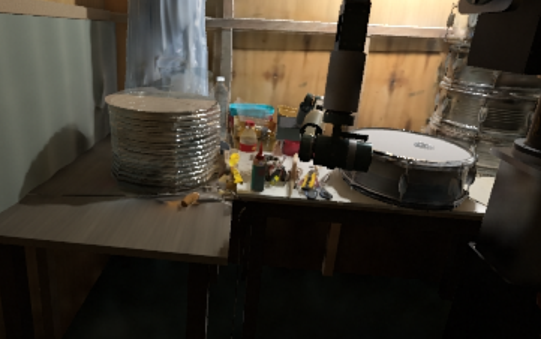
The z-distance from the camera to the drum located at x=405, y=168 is 108.7cm.
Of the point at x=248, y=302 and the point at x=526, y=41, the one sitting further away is the point at x=248, y=302.
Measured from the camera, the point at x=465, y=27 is 138.2cm away.
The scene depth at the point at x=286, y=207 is 116.6cm.
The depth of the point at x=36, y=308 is 116.0cm.
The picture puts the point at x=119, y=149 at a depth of 102.0cm.
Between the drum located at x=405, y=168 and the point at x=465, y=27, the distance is 68.6cm.
